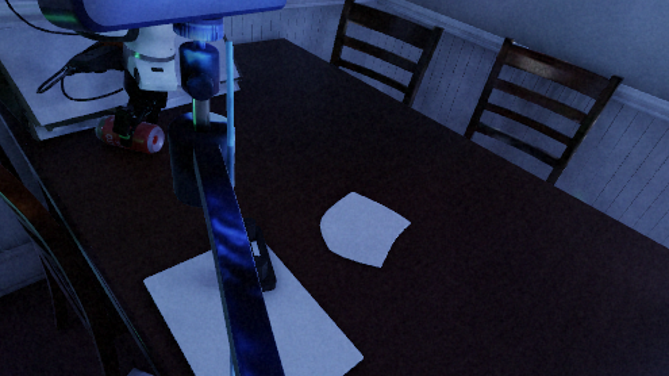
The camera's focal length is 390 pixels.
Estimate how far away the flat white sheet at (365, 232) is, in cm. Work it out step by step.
Physical size: about 14.8 cm
Edge pixels: (327, 211), (390, 246)
Apparent size = sqrt((390 - 327)^2 + (246 - 211)^2) = 72 px
Distance = focal length * physical size / apparent size = 390 * 14.8 / 72 = 80.2 cm
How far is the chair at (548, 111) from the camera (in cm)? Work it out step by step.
Physical size: about 40.4 cm
Edge pixels: (486, 80), (589, 131)
Apparent size = sqrt((589 - 486)^2 + (131 - 80)^2) = 115 px
Distance = focal length * physical size / apparent size = 390 * 40.4 / 115 = 137.0 cm
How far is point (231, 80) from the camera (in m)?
0.263
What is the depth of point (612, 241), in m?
0.910
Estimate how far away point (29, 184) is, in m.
1.233
